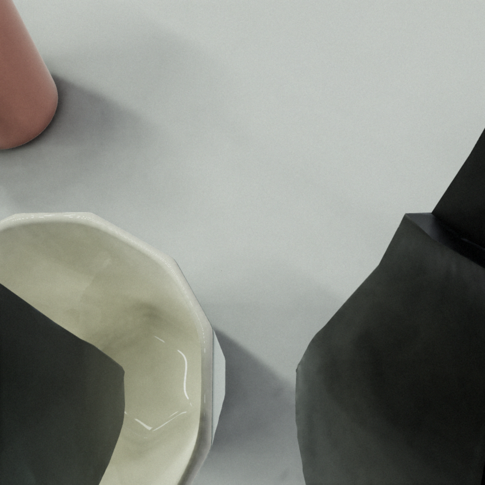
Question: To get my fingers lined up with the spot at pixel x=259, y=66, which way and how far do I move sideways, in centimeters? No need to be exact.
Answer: right by 2 centimeters

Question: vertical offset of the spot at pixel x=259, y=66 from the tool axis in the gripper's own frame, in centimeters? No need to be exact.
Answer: up by 9 centimeters

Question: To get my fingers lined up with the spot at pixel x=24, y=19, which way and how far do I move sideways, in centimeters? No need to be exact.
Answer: left by 13 centimeters

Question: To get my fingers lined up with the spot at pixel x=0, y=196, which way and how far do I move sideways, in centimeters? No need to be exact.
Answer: left by 13 centimeters

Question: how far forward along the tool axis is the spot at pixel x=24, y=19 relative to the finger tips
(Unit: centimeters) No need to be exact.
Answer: 22 centimeters

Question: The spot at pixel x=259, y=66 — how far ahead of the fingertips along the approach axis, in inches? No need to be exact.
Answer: 8 inches

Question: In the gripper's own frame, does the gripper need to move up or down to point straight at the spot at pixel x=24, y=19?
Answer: up

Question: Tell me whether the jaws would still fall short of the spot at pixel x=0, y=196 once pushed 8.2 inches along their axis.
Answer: no

